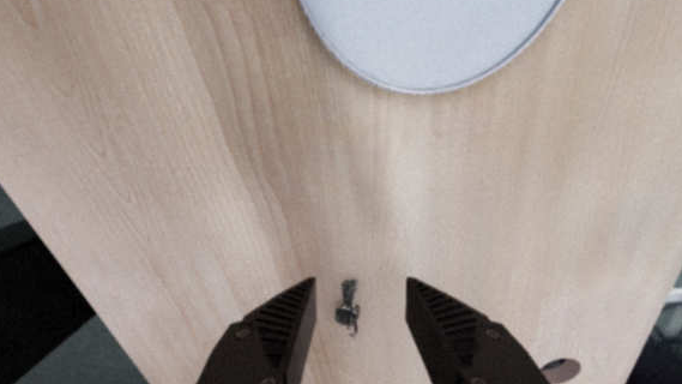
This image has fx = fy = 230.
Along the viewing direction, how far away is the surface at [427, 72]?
About 15.2cm.
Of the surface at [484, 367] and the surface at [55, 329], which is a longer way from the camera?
The surface at [55, 329].
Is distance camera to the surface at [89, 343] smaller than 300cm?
Yes.
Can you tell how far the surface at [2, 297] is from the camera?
About 29.5cm.
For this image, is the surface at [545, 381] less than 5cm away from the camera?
No.
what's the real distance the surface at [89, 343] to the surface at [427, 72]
About 186.5cm.
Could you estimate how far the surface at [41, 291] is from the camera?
About 32.8cm.
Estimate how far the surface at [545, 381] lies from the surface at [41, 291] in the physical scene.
About 54.1cm.
